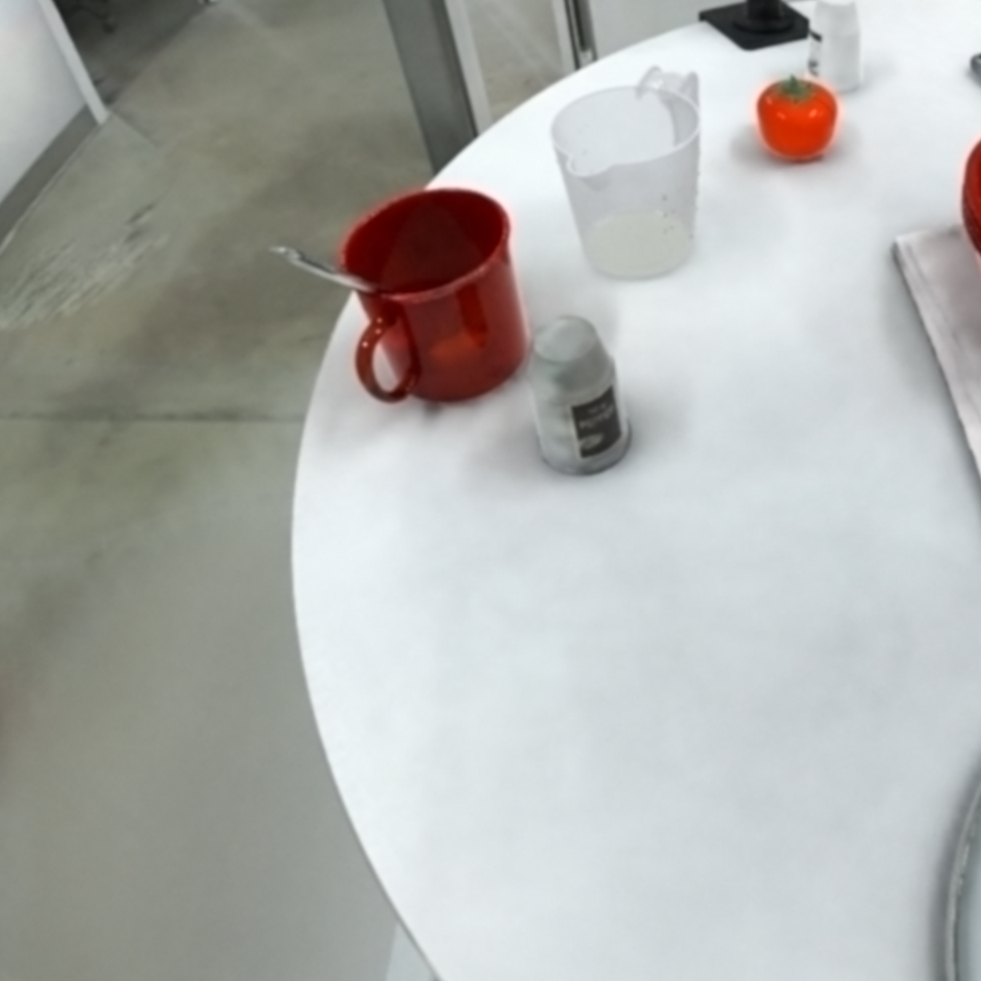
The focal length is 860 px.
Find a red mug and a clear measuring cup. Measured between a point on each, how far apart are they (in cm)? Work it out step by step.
Red mug: at (440, 326), depth ≈ 40.0 cm
Clear measuring cup: at (636, 181), depth ≈ 42.1 cm
Gap in the image plane ≈ 12.3 cm
Depth gap = 42.1 - 40.0 = 2.1 cm
Total distance = √(gap in the image plane² + depth gap²) = √(12.3² + 2.1²) = 12.5 cm
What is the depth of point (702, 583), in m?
0.36
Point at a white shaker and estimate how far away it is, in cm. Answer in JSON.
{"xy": [834, 8], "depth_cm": 53.5}
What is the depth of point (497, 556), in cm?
38.3
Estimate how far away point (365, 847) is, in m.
0.31
